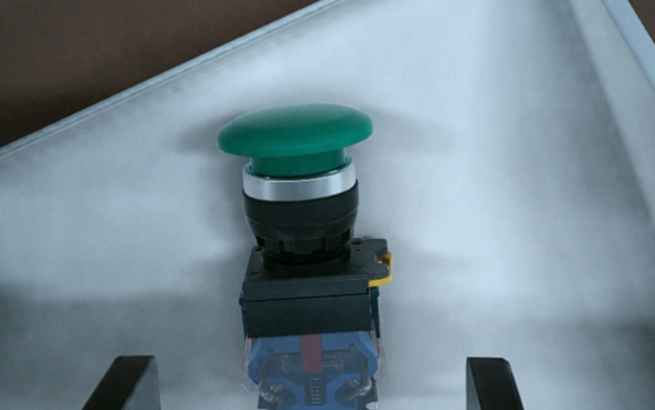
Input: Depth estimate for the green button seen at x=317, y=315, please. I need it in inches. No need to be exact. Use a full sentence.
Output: The range from the camera to the green button seen at x=317, y=315 is 8in.
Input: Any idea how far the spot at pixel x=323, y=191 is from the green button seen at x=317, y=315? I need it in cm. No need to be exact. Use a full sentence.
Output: The 3D distance between the spot at pixel x=323, y=191 and the green button seen at x=317, y=315 comes to 3cm.
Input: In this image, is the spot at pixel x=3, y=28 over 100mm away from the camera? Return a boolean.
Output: True
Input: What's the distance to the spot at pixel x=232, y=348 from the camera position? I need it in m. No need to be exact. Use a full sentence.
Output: The spot at pixel x=232, y=348 sits 0.25m from the camera.
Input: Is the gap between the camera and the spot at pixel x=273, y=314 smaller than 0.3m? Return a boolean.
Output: True
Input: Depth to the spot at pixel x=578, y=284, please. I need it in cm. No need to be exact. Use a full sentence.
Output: Along the camera's viewing axis, the spot at pixel x=578, y=284 is 24cm out.
